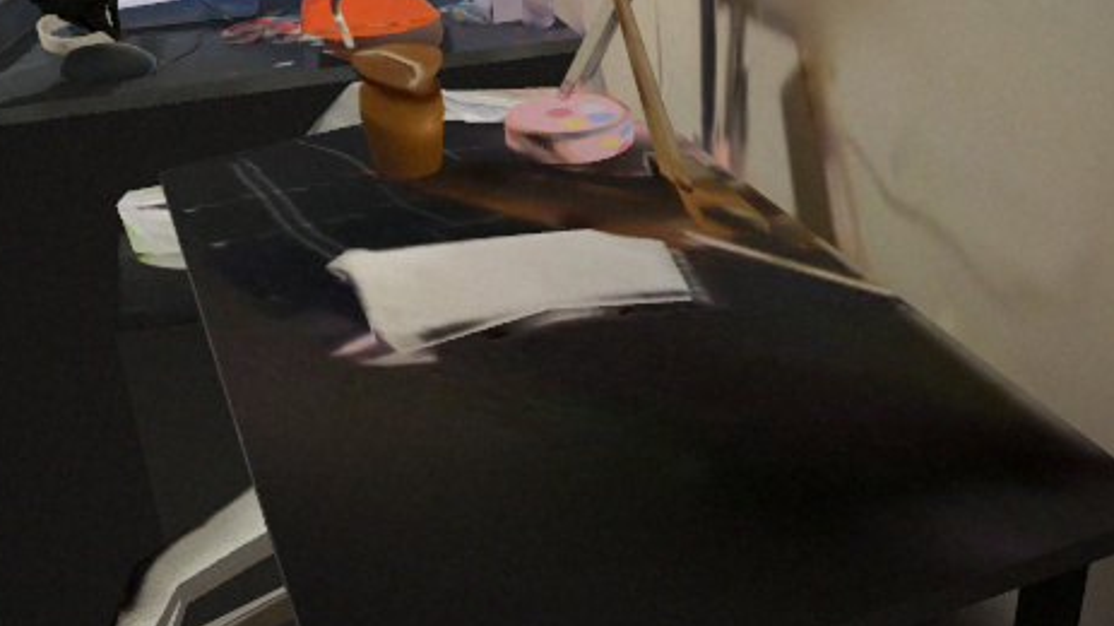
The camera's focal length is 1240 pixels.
Input: Does the brown container at column 395, row 102 surpass 3 cm in width? True or false?
Output: true
Input: Checking: how far is the brown stand at column 735, row 215 from my camera right now? Reply in plain English.
Output: 100.1 cm, roughly.
Input: If you measured from the camera, would the brown container at column 395, row 102 or the white sheet at column 405, row 282 be closer? Reply in plain English.
Output: That's the white sheet.
Input: The brown container at column 395, row 102 — how long is it? Reply in plain English.
Output: Somewhere around 11.9 cm.
